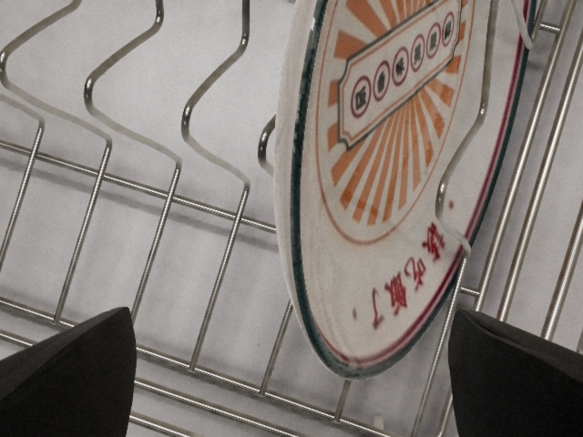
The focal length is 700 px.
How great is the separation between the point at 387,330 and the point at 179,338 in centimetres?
11.0

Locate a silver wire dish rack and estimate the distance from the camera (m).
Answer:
(239, 217), 0.278 m

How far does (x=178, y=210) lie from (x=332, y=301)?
0.132 m

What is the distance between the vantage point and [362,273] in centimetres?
22.3

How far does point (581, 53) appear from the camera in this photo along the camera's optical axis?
250 millimetres

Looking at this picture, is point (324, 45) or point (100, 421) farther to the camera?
point (324, 45)

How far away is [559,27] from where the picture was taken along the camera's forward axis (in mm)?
276

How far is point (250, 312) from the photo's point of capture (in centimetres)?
30.6

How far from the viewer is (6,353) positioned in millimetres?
312

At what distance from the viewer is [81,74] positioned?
320mm

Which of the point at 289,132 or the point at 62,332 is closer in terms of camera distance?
the point at 62,332

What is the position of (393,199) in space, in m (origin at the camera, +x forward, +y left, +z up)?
(0.233, -0.034, 0.006)

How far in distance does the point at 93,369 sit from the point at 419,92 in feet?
0.540

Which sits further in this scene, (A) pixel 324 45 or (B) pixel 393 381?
(B) pixel 393 381

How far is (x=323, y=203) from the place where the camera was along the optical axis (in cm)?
18.9

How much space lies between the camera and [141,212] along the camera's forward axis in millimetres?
313

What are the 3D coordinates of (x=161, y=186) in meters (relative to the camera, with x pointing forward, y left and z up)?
(0.313, 0.058, 0.015)

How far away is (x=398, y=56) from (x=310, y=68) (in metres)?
0.080
